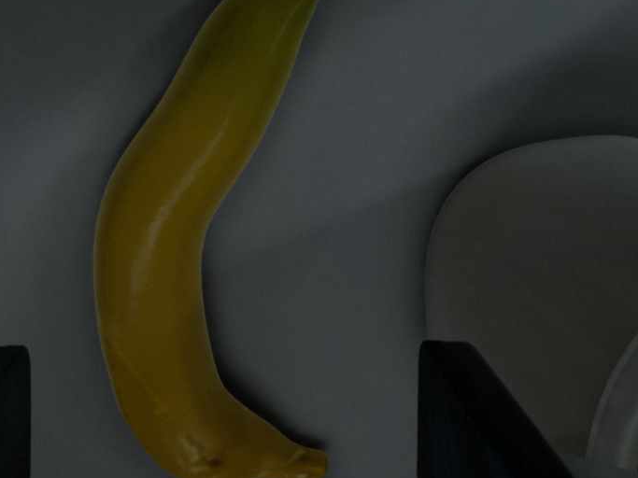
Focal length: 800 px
Point (273, 401), left or right of the fingertips, and how much?
right: 1.6 cm

How far does the hand have to reach forward to get level with the yellow banana seen at (227, 80)?
around 14.3 cm

How far is point (313, 341) from where the fingertips are?
around 19.9 cm

How far forward along the tool axis does point (273, 401) sit relative to the gripper's fingertips?
around 18.6 cm

What vertical correction in the tool frame aligns the tool tip with the yellow banana seen at (227, 80)?
up: 3.5 cm

